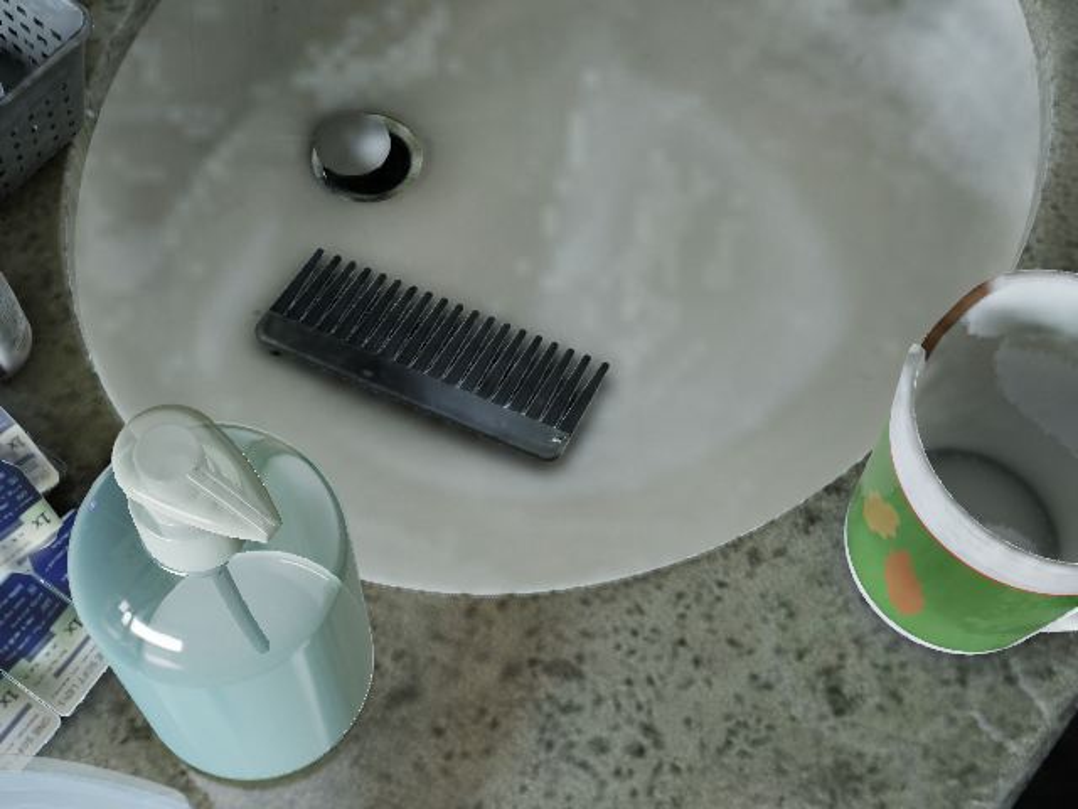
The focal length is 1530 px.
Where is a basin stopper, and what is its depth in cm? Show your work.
Location: (356, 147)
Endpoints: (315, 145), (390, 145)
Apparent size = 390 - 315 = 75 px
Actual size ≈ 3.6 cm
Distance = focal length · actual size / apparent size = 1530 · 3.6 / 75 = 73.4 cm
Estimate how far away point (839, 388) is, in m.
0.66
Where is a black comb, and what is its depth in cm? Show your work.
Location: (433, 391)
Endpoints: (283, 290), (582, 415)
Apparent size = √((582 - 283)² + (415 - 290)²) = 324 px
Actual size ≈ 15.1 cm
Distance = focal length · actual size / apparent size = 1530 · 15.1 / 324 = 71.3 cm
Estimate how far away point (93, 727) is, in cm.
48.2
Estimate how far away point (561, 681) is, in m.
0.50
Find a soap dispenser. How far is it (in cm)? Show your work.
Location: (243, 681)
Endpoints: (111, 667), (343, 507)
Apparent size = √((343 - 111)² + (667 - 507)²) = 282 px
Actual size ≈ 6.9 cm
Distance = focal length · actual size / apparent size = 1530 · 6.9 / 282 = 37.4 cm
